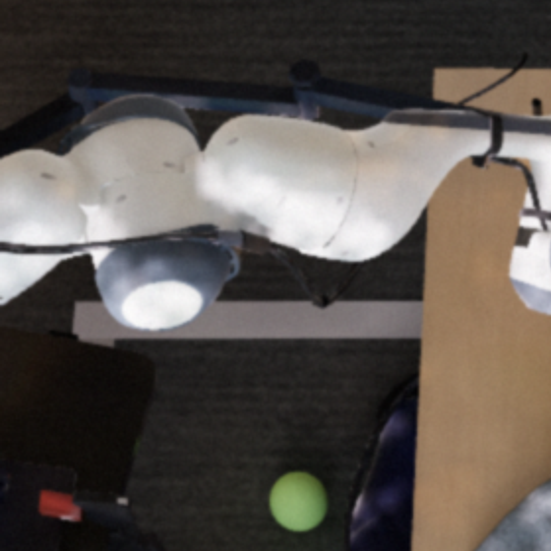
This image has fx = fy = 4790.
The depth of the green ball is 17.4 ft.
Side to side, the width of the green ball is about 0.2 ft.
